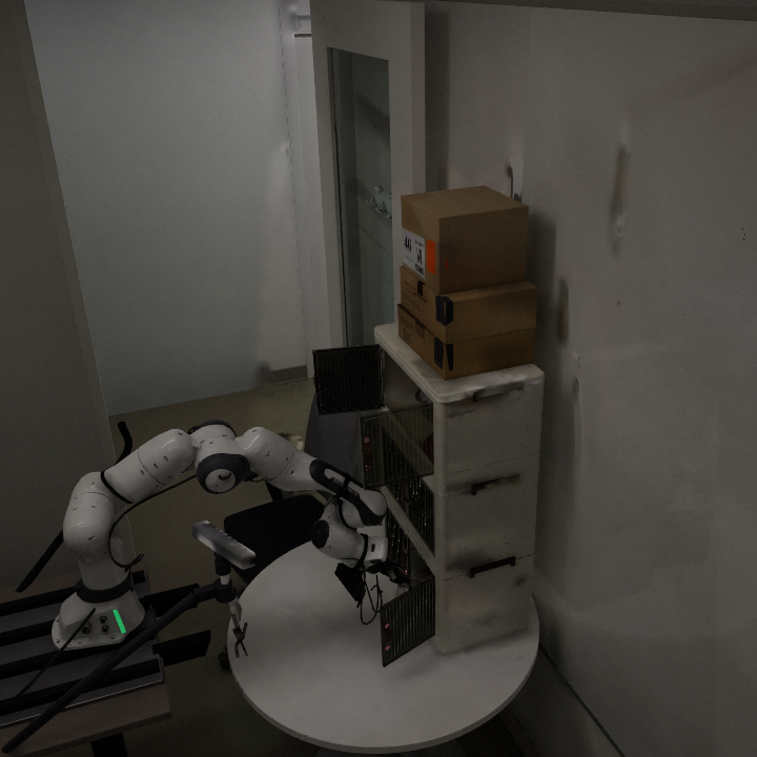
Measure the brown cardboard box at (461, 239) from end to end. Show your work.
True span ≈ 32.9 cm
Edges: (402, 247), (527, 232)
Span in pixels = √((527 − 402)² + (247 − 232)²) = 126 px
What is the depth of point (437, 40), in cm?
244.9
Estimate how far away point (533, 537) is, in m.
2.27
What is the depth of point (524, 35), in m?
2.01
